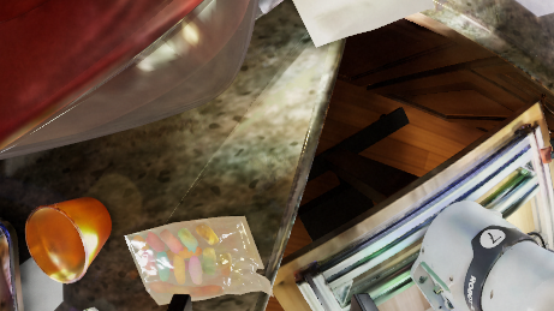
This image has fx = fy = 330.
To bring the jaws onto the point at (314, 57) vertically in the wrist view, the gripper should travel 14.6 centimeters up.
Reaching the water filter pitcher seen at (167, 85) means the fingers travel 4.4 centimeters to the left, 9.5 centimeters up and 1.5 centimeters forward.
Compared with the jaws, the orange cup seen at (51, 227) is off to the left.
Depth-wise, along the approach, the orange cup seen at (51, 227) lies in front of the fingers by 16.9 centimeters.
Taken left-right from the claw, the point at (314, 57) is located 5.2 centimeters to the right.
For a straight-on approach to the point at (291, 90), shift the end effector 2.8 centimeters to the right and 10.9 centimeters up.
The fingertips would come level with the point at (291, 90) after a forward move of 21.6 centimeters.
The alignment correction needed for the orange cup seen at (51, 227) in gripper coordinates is 23.5 centimeters to the left and 2.9 centimeters down.
